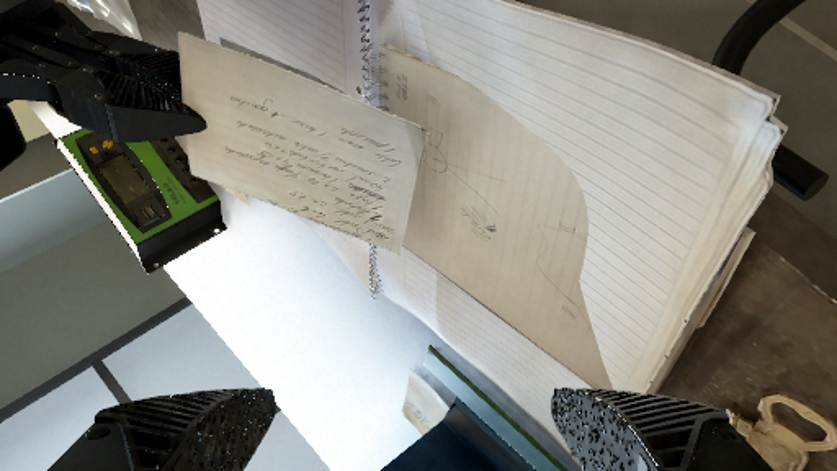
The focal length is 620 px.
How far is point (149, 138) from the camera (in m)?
0.363
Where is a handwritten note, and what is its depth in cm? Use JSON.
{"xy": [290, 125], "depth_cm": 35.1}
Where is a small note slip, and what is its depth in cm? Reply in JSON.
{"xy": [422, 398], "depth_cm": 59.2}
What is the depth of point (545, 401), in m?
0.426
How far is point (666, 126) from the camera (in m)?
0.243
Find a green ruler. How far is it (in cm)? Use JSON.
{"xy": [522, 439], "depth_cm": 48.9}
